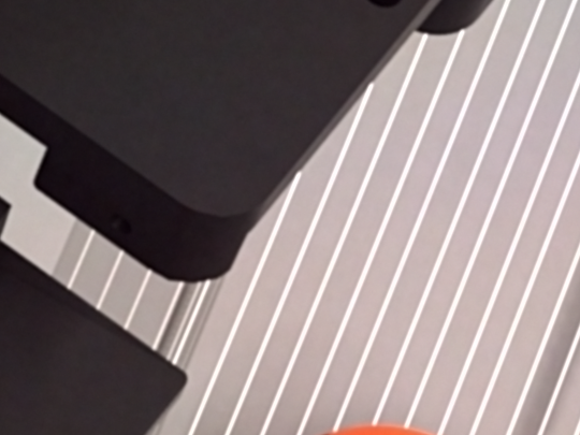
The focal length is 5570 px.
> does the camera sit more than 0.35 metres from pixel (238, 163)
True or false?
True.
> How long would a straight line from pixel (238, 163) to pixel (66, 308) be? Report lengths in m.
0.03
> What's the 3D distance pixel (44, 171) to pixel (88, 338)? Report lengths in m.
0.02
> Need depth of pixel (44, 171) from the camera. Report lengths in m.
0.50
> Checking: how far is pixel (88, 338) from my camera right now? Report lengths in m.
0.52
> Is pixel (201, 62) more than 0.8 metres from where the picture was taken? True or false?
False.
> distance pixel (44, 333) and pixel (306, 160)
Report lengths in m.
0.03
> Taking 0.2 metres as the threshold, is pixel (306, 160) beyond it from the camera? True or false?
True.
